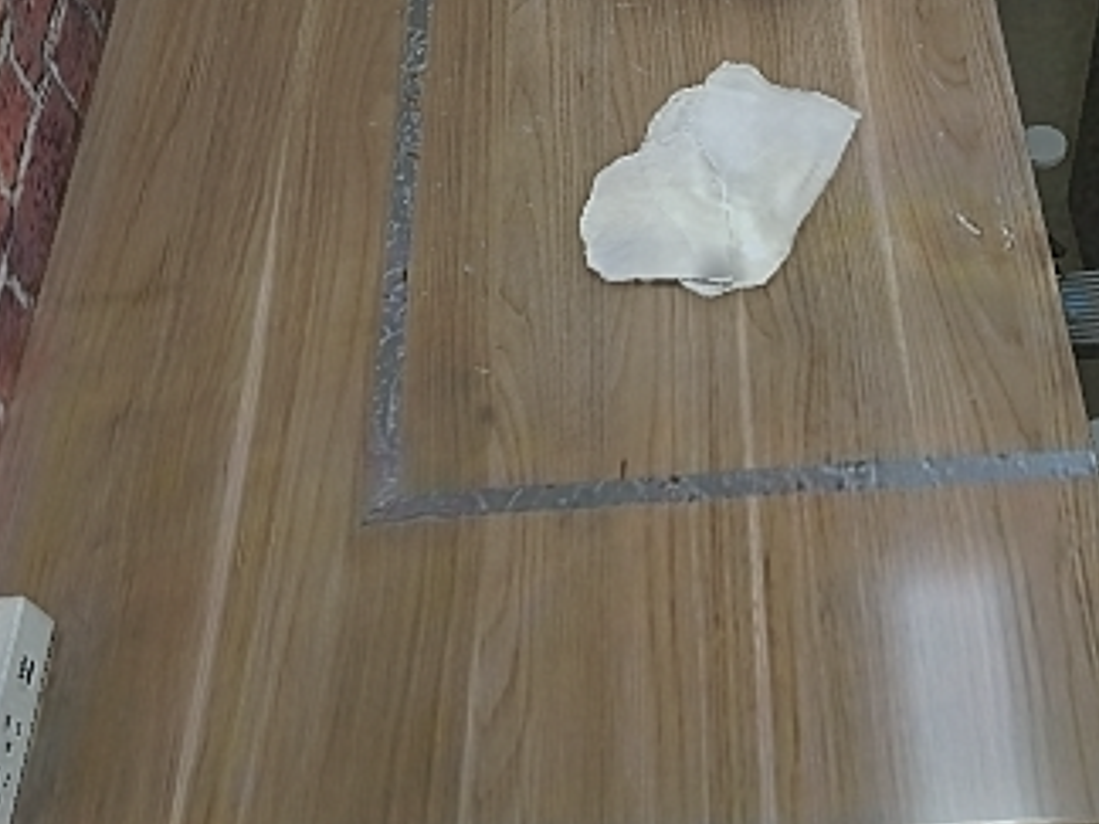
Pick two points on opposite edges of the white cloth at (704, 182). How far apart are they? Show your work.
Real size ≈ 13.4 cm
Edges: (638, 151), (799, 226)
Size in the image = √((799 - 638)² + (226 - 151)²) = 178 px
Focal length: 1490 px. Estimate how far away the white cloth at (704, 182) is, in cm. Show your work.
Depth = focal length × real size / size in the image = 1490 × 13.4 / 178 = 112.2 cm
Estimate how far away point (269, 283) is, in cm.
108.9
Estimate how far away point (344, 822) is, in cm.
85.3
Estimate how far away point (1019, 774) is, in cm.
83.4
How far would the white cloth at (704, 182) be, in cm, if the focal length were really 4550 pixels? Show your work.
Depth = focal length × real size / size in the image = 4550 × 13.4 / 178 = 342.5 cm
